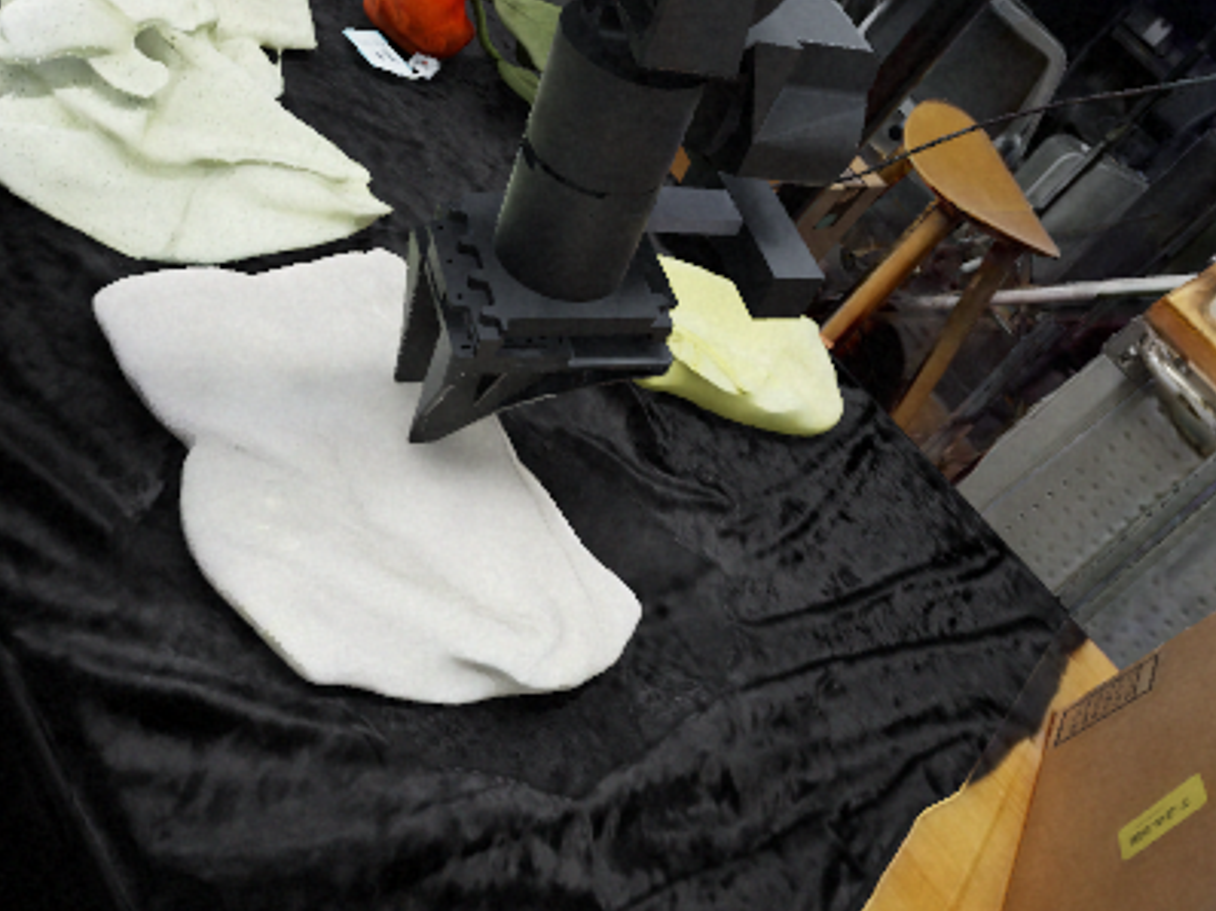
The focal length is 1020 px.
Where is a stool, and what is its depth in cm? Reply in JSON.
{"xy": [970, 178], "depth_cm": 175.7}
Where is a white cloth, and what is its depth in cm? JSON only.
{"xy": [447, 585], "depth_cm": 43.0}
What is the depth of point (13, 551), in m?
0.373
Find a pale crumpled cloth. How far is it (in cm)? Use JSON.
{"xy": [181, 129], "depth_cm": 52.9}
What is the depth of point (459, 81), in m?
0.781
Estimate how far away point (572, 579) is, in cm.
47.9
